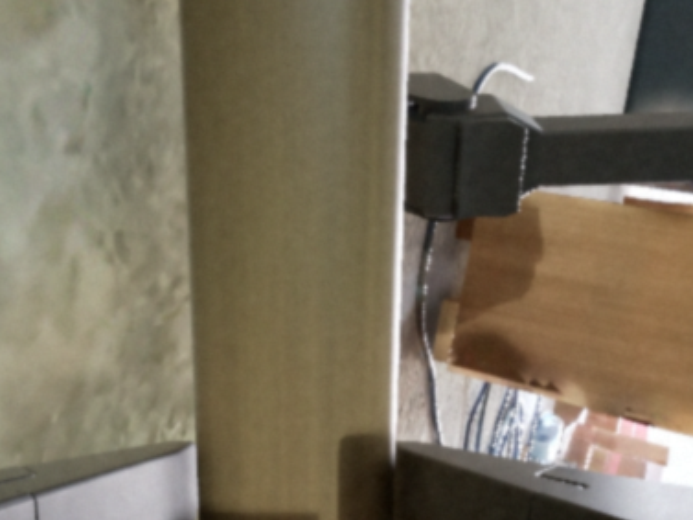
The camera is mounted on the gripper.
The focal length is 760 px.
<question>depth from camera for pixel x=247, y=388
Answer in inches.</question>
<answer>About 3.6 inches from the camera.</answer>
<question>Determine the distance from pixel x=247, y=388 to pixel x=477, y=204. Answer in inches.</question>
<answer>About 16.3 inches, straight-line.</answer>
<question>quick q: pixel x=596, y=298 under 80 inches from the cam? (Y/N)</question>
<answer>Y</answer>
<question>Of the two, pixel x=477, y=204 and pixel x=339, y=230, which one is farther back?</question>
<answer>The more distant is pixel x=477, y=204.</answer>
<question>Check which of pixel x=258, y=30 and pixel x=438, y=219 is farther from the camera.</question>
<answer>The farther one is pixel x=438, y=219.</answer>
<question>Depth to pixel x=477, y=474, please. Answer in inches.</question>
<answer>Looks like 2.8 inches.</answer>
